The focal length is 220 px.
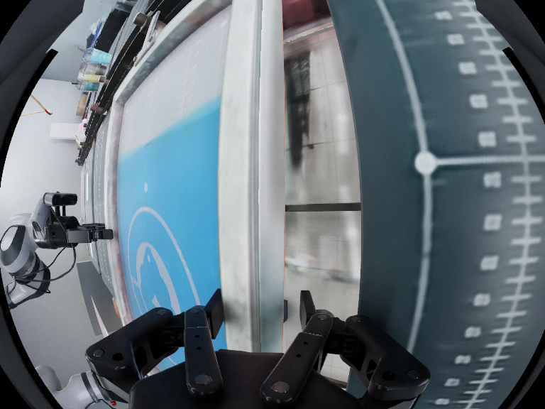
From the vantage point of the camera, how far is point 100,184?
1.812 feet

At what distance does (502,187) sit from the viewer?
6.2 centimetres

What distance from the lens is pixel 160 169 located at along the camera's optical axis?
0.238 metres

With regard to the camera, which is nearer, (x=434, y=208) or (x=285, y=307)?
(x=434, y=208)

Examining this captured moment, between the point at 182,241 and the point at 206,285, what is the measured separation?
5.4cm

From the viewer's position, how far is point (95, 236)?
13.58 inches

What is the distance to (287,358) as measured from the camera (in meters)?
0.068

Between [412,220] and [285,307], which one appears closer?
[412,220]

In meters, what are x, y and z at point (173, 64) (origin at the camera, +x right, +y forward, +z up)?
(-0.133, 0.231, 0.188)

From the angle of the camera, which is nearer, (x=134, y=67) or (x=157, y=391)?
(x=157, y=391)

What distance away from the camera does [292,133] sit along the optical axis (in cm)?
107.3

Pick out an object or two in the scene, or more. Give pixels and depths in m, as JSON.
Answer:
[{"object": "blue plastic cup", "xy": [101, 58], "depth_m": 0.694}]

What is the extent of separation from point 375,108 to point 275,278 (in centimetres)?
11.5

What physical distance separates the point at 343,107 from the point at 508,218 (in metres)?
0.983

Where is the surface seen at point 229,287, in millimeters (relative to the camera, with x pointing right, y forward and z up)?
(-27, 129, -53)

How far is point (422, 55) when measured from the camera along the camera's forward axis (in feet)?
0.261

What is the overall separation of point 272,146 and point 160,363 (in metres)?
0.483

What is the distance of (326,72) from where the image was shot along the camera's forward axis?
0.937m
